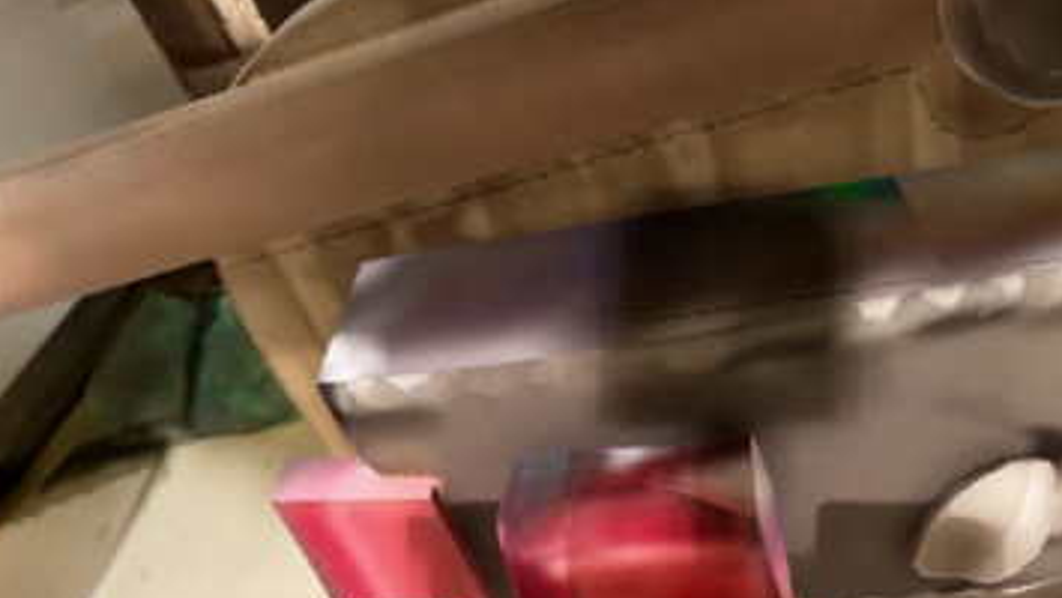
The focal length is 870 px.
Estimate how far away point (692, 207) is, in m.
0.188
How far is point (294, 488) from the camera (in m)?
0.176
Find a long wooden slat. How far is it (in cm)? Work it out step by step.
Pixel: (809, 19)
Endpoints: (413, 30), (464, 182)
Size in pixels = sqrt((464 - 413)**2 + (182 - 30)**2) = 160 px
Actual size ~ 2.9 cm
Distance from the camera = focal length * actual size / size in pixels = 870 * 2.9 / 160 = 15.8 cm
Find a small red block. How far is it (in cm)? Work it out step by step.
Pixel: (713, 584)
Endpoints: (508, 571), (786, 553)
Size in pixels = sqrt((786 - 508)**2 + (571 - 553)**2) = 279 px
Actual size ~ 4.8 cm
Distance from the camera = focal length * actual size / size in pixels = 870 * 4.8 / 279 = 15.0 cm
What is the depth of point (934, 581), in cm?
19.0
